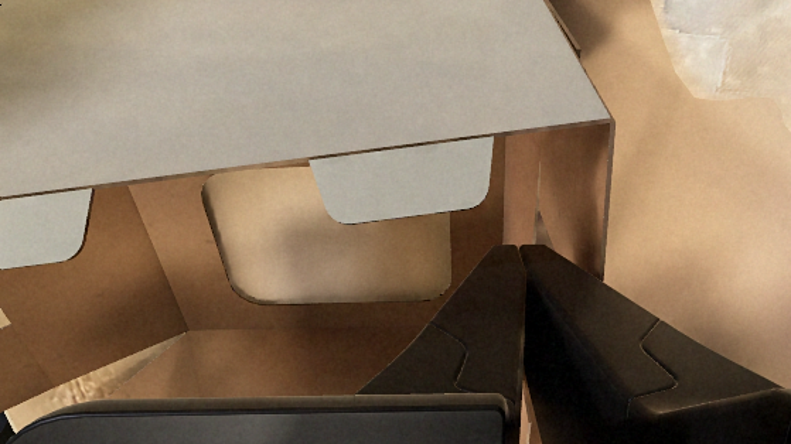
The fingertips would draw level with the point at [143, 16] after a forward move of 0.030 metres.
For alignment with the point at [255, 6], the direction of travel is left.
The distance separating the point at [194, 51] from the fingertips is 0.064 metres.
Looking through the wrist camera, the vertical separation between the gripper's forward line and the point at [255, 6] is 0.039 metres up.
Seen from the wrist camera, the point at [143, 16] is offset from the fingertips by 0.066 metres left.
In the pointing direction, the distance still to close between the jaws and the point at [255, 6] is 0.031 metres.
